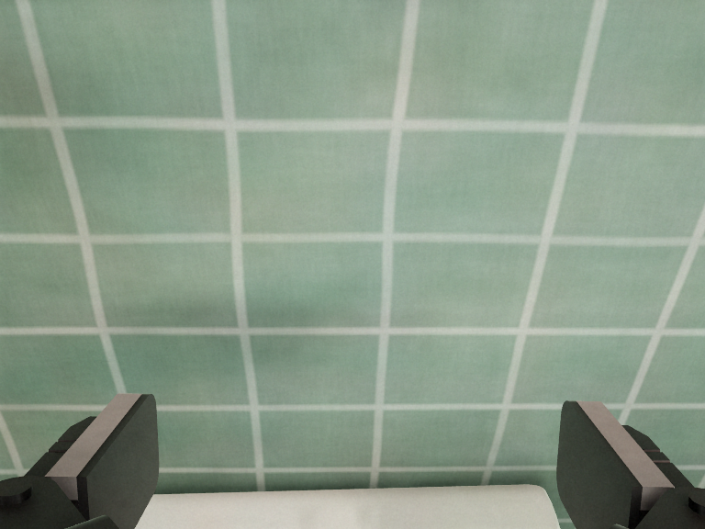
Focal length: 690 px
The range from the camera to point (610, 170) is 8 inches.
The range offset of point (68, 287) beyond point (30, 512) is 5 inches.
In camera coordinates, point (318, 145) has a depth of 8 inches.
